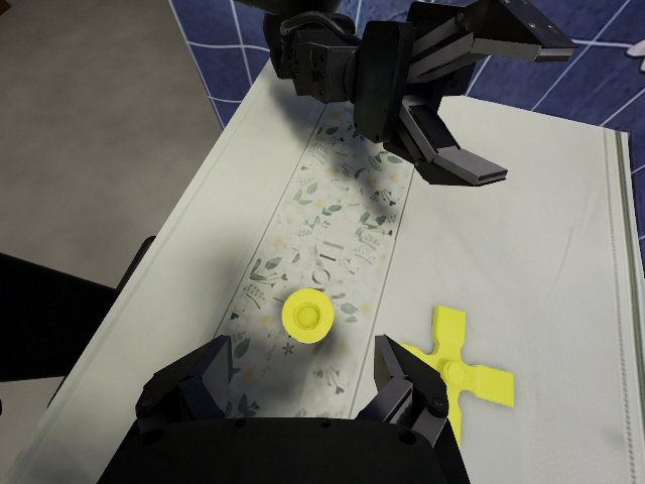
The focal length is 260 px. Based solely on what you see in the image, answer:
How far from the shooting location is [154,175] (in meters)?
1.24

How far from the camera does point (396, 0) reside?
1.257ft

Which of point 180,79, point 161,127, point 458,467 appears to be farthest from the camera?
point 180,79

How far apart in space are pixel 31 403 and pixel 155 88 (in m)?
1.50

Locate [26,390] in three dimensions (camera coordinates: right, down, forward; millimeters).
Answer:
(-999, 502, 890)

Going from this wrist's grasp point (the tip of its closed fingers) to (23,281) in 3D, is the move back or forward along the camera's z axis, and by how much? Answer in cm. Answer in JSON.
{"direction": "forward", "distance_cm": 16.2}

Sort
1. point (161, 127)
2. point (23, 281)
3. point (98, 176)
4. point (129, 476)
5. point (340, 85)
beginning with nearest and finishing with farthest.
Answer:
point (129, 476) < point (340, 85) < point (23, 281) < point (98, 176) < point (161, 127)

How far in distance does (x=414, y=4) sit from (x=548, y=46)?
100 millimetres

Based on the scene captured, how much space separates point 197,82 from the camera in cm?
148.3

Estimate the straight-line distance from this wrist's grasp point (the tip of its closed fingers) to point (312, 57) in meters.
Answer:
0.24

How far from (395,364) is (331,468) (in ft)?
0.23

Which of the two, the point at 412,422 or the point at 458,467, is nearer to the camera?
the point at 458,467

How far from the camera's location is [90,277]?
1.04 m

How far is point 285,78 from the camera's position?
0.33 metres

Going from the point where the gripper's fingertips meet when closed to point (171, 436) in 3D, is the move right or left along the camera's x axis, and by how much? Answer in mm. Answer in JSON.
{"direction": "left", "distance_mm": 29}

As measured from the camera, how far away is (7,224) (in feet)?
3.68

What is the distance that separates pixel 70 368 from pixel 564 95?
887 mm

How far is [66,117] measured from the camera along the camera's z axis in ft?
4.45

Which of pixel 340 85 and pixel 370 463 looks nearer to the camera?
pixel 370 463

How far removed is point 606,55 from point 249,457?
0.57 meters

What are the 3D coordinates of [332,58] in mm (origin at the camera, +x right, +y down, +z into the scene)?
(8, -151, 217)

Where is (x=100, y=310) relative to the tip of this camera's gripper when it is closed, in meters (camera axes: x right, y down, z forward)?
(-0.369, 0.051, 0.285)

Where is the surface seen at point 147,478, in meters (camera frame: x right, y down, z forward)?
(-0.040, 0.054, 0.060)

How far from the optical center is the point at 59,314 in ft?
1.26

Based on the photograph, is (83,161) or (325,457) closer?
(325,457)

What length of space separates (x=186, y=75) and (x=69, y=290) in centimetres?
156.6

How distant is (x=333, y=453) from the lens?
6.6 centimetres
